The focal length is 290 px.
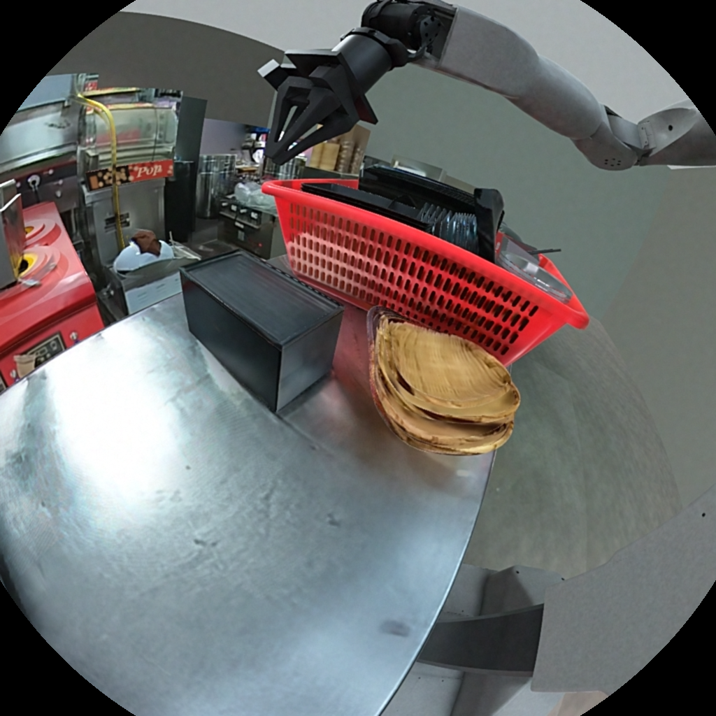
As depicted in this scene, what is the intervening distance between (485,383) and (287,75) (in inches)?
16.65

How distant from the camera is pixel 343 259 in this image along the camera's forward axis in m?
0.412

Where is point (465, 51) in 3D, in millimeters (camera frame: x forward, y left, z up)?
(165, -112, 321)

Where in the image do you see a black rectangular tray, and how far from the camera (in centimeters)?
[345,193], 44.6 centimeters

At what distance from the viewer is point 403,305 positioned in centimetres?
41.5

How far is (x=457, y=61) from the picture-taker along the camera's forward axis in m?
0.178

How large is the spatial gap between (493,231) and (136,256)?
1.377 meters

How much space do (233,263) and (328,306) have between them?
140 millimetres

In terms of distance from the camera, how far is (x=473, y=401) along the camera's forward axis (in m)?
0.256

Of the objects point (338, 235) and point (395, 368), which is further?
point (338, 235)

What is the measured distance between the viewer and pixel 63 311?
408 mm

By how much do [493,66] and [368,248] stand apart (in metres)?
0.293

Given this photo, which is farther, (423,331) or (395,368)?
(423,331)

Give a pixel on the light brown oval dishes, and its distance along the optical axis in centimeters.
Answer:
[417, 357], 35.7 centimeters

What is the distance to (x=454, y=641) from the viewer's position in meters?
0.358

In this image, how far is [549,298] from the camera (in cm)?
27.1

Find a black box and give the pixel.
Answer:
(261,331)

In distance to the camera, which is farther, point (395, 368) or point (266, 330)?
point (395, 368)

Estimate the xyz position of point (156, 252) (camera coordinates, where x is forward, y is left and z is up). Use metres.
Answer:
(1.045, 0.922, 0.481)

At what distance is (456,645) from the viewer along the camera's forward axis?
0.343 metres
